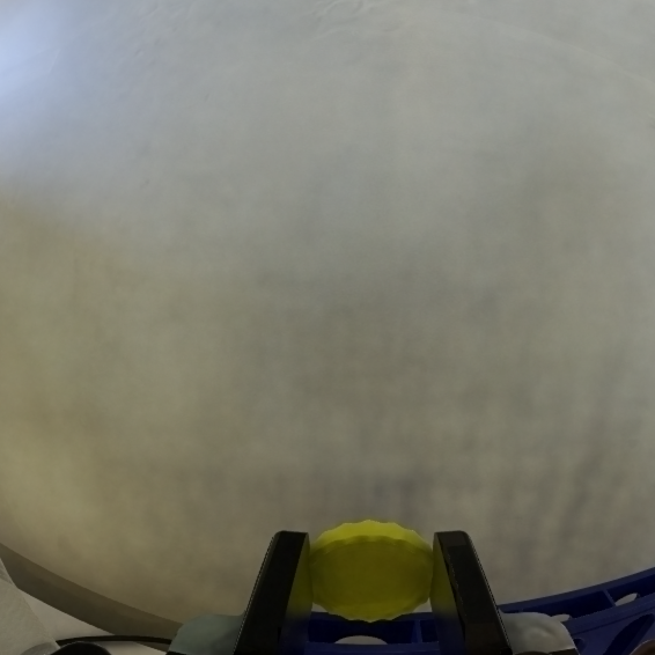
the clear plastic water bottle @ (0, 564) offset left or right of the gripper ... Left 28.0cm
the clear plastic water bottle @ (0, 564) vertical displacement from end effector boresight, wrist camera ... Down 12.1cm
